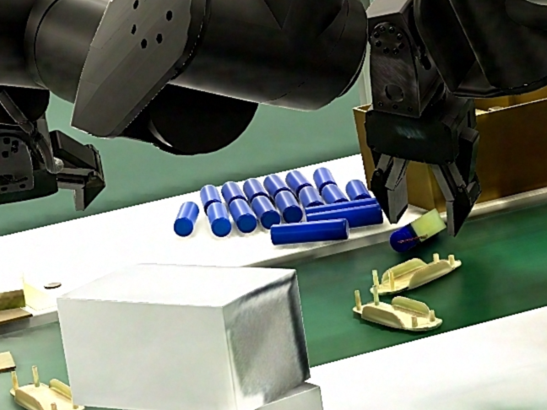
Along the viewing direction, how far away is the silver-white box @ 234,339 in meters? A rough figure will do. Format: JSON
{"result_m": 1.6}
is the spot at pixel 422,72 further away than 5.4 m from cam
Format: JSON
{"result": false}
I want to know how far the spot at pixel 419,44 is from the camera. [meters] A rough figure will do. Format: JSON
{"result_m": 2.1}
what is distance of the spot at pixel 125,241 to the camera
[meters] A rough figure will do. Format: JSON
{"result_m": 2.4}
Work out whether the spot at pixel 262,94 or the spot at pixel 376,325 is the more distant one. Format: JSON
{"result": "spot at pixel 376,325"}
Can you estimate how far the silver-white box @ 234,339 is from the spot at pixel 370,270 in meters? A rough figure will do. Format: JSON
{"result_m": 0.6}
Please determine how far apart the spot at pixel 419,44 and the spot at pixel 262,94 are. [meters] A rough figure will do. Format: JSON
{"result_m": 0.6}
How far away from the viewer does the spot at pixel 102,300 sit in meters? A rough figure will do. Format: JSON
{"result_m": 1.7}
